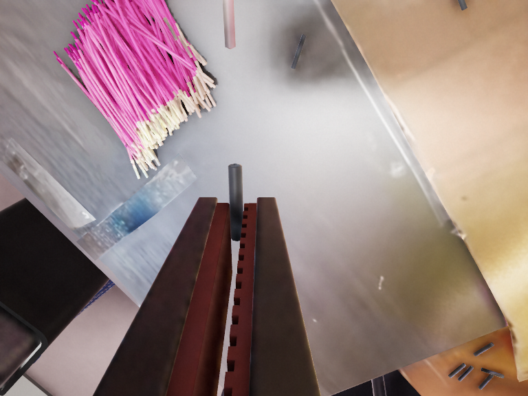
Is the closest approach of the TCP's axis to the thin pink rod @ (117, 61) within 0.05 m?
no
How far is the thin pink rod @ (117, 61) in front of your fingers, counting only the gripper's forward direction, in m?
0.187
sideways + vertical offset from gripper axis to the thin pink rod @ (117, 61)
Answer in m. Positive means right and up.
[-0.091, 0.027]
